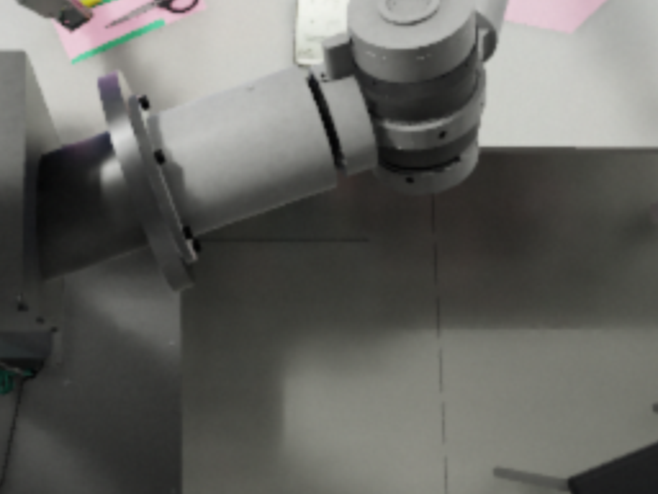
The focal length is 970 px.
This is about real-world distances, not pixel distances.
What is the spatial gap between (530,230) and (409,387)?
0.443 meters

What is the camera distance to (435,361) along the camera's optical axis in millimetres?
2115

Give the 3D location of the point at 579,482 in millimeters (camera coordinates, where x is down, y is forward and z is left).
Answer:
(387, 1652, -407)

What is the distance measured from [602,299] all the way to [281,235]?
0.718 m

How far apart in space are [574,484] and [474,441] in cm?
45.8

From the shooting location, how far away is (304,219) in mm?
2115

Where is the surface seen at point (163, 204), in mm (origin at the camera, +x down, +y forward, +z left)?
(-29, 642, 112)

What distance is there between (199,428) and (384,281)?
1.665ft

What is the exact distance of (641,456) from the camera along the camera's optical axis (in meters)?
1.678

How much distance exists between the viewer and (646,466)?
1675 mm

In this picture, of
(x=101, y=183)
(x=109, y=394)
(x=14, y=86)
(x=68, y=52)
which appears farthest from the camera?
(x=109, y=394)

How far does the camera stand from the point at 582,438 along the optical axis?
2.144 meters

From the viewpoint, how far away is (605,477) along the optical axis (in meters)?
1.660

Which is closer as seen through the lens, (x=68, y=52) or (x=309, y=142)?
(x=309, y=142)

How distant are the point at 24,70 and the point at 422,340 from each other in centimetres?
159.6

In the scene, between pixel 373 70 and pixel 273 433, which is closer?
pixel 373 70

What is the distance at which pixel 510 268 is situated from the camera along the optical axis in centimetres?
217.8

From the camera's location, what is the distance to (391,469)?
2.061 metres

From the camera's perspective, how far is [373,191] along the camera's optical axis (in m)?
2.153

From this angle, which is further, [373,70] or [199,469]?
[199,469]

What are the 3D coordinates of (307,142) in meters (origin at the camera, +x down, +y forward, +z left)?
(-0.071, 0.666, 0.016)

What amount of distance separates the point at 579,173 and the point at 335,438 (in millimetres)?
807

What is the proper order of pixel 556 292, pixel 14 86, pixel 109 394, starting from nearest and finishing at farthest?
pixel 14 86, pixel 109 394, pixel 556 292
